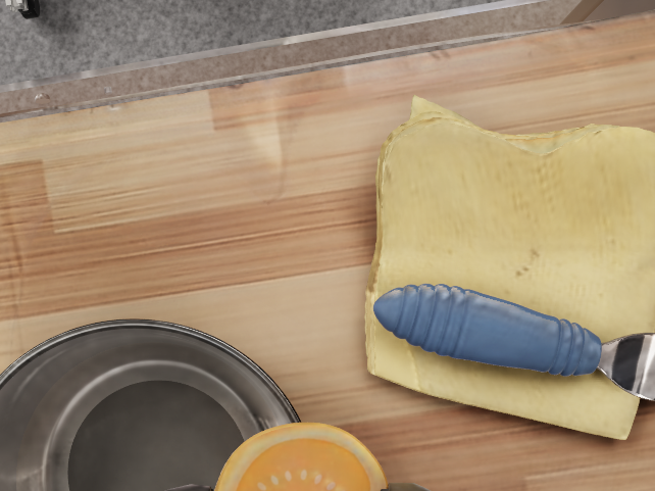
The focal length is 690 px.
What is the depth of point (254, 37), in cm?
88.6
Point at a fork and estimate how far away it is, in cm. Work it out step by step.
Location: (468, 315)
Edge pixels: (511, 367), (524, 306)
Size in pixels = sqrt((524 - 511)^2 + (367 - 306)^2) = 62 px
Physical size ≈ 2.2 cm
Distance from the camera = focal length * physical size / size in pixels = 690 * 2.2 / 62 = 24.5 cm
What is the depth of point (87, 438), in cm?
27.1
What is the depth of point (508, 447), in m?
0.267
